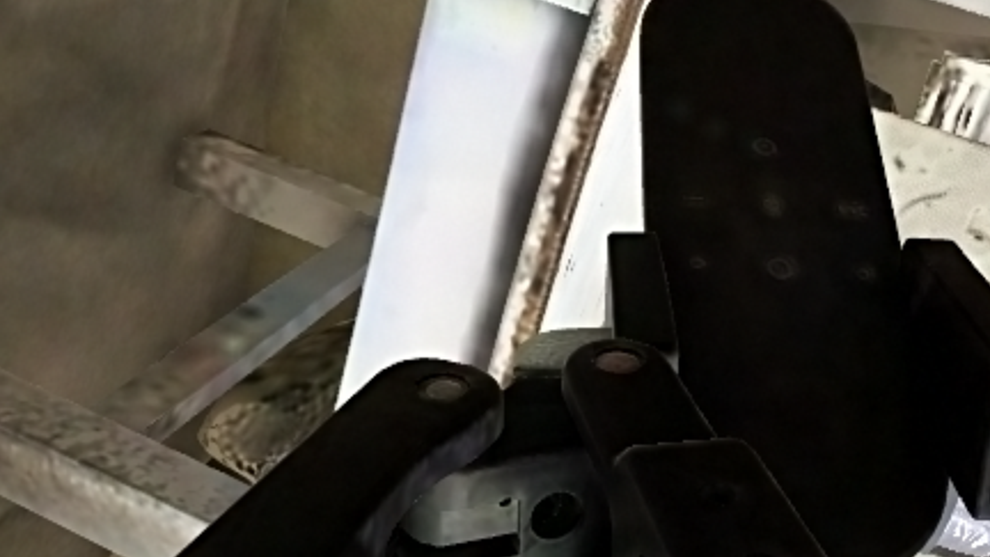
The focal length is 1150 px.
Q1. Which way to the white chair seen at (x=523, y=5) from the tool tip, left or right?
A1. left

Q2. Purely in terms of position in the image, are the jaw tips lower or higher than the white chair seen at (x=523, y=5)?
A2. lower

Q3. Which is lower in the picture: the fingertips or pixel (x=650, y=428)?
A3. pixel (x=650, y=428)

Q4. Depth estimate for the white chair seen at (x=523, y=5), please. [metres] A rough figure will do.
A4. 0.31 m

